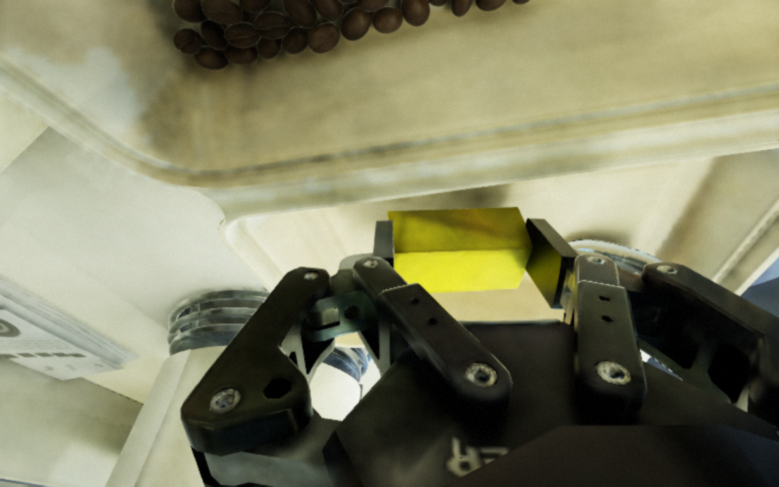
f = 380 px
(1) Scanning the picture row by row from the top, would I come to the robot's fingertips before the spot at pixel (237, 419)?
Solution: Yes.
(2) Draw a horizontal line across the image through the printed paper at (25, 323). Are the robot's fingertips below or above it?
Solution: Above.
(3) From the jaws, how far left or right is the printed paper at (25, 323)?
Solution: 327 millimetres left.
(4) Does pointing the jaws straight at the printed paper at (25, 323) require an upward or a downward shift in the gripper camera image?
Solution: Down.
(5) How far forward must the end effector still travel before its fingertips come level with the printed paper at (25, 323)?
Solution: Approx. 100 millimetres.
